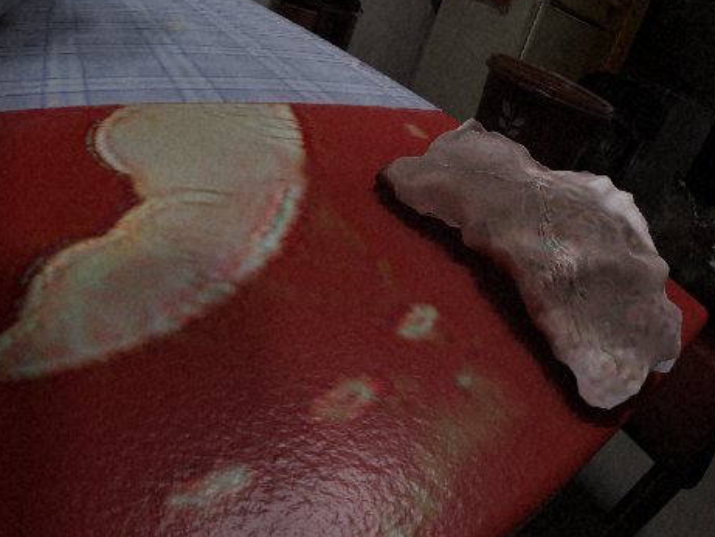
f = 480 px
### closer to camera: the spot at <300, 45> or the spot at <416, 370>?
The spot at <416, 370>.

### How far is the crumpled tissue seen at <560, 222> from me, looking through this camera?
Roughly 4.3 in.

### Need to know if the spot at <346, 222> is further from the camera than the spot at <320, 430>. Reply YES or NO.
YES.

### What depth does the camera see the spot at <197, 256> at?
Roughly 3.8 in.

### i need the depth for the spot at <588, 281>
Roughly 3.8 in.

